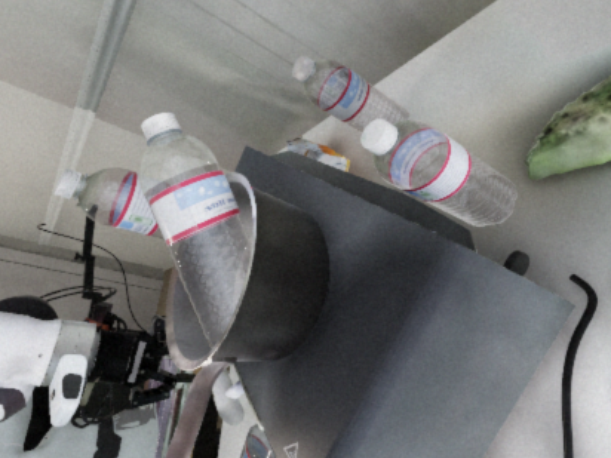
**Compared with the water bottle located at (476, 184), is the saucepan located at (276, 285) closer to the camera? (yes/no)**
yes

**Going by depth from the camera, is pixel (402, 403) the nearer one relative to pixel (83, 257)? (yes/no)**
yes

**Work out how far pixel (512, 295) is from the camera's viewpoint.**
It's about 253mm away.

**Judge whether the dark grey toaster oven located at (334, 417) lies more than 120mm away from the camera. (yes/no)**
yes

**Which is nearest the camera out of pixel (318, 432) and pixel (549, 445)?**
Looks like pixel (318, 432).

